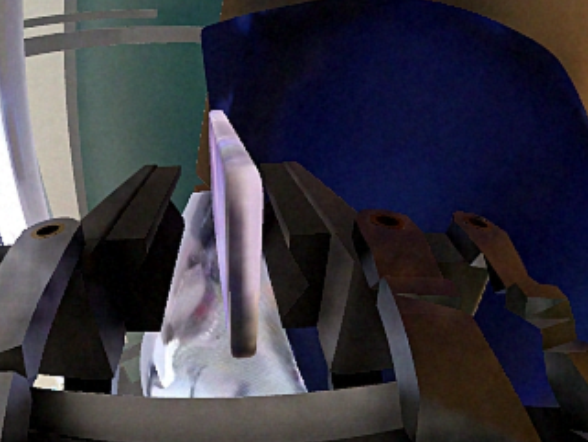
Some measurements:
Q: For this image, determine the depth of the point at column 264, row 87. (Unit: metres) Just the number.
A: 0.219
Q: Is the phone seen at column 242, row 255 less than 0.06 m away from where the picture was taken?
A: no
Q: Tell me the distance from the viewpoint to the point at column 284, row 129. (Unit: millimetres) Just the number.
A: 185
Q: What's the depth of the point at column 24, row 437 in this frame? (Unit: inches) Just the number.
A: 0.6
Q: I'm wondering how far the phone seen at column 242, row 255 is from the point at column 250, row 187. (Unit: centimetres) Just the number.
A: 2.1
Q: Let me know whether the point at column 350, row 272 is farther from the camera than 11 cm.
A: no
